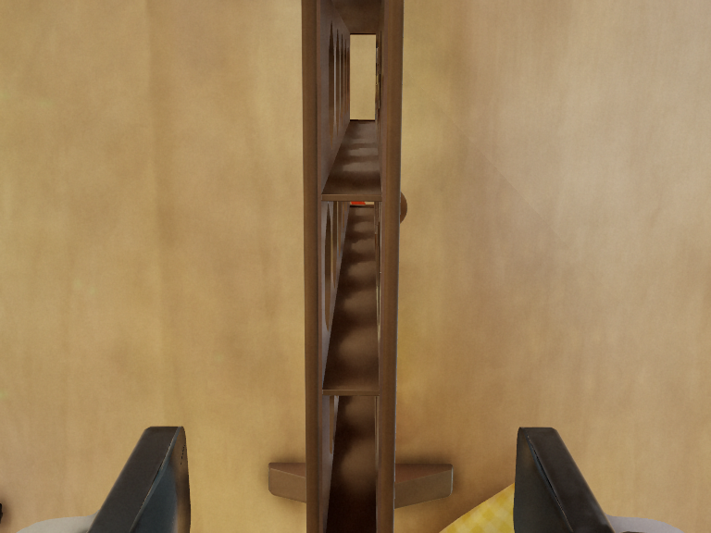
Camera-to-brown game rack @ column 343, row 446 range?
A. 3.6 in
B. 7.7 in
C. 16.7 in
B
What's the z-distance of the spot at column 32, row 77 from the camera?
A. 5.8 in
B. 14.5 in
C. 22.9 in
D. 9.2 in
B
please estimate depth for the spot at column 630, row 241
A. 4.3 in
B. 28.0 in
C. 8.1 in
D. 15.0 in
D
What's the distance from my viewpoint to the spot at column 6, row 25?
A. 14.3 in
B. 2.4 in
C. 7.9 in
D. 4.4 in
A
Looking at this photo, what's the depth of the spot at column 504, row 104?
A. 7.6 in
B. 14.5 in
B
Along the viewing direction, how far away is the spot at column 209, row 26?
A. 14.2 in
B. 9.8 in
A
